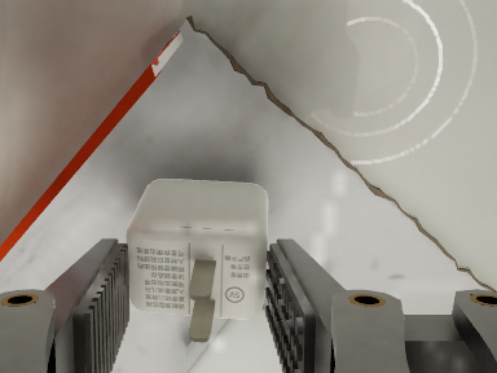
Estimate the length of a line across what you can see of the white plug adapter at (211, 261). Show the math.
True size ≈ 3.7 cm
Endpoints: (128, 257), (266, 264)
Apparent size = √((266 - 128)² + (264 - 257)²) = 138 px
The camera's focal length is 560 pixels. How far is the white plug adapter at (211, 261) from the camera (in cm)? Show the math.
Distance from the camera = focal length × true size / apparent size = 560 × 3.7 / 138 = 15.0 cm
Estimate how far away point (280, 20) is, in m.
0.168
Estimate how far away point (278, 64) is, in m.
0.174
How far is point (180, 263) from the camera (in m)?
0.148
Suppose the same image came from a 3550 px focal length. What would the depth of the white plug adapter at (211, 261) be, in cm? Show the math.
Distance from the camera = focal length × true size / apparent size = 3550 × 3.7 / 138 = 95.2 cm
